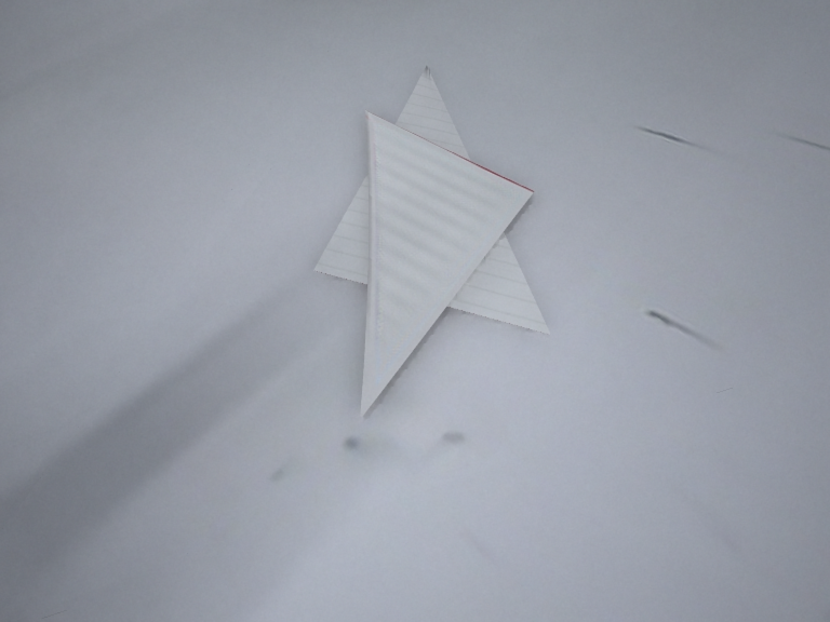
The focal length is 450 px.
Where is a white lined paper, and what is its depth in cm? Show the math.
Pixel: (512, 296)
Endpoints: (465, 311), (527, 283)
Apparent span = √((527 − 465)² + (311 − 283)²) = 68 px
True span ≈ 2.5 cm
Distance = focal length × true span / apparent span = 450 × 2.5 / 68 = 16.5 cm
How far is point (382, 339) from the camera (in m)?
0.152
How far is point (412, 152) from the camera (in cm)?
19.5
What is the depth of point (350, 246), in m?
0.173
